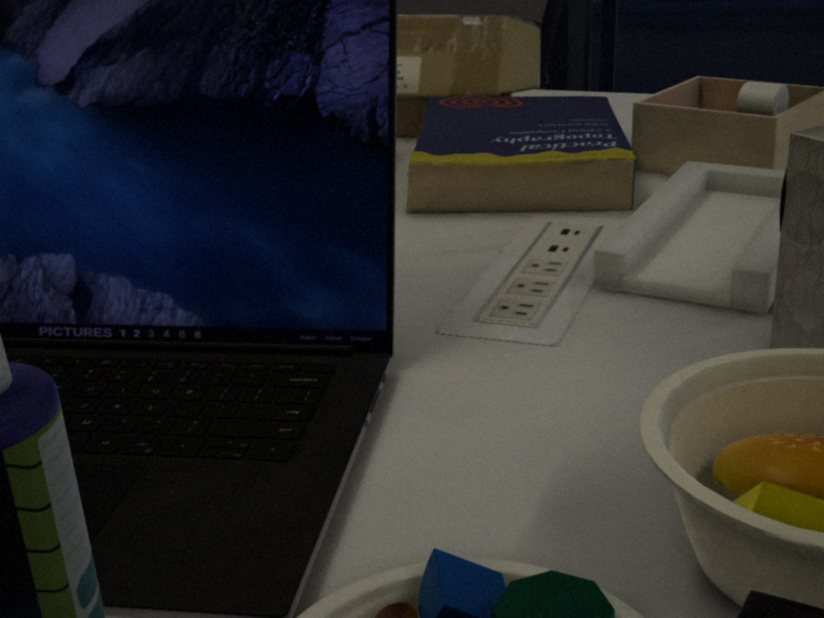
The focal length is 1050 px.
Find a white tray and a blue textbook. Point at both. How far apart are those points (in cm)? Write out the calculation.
White tray: pixel (723, 254), depth ~ 72.1 cm
Blue textbook: pixel (599, 167), depth ~ 83.6 cm
Offset across the image ~ 9.9 cm
Depth offset = 83.6 - 72.1 = 11.5 cm
Distance = sqrt(offset across the image**2 + depth offset**2) = sqrt(9.9**2 + 11.5**2) = 15.2 cm
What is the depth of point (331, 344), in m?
0.608
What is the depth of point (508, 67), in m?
1.089
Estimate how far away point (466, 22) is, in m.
1.126
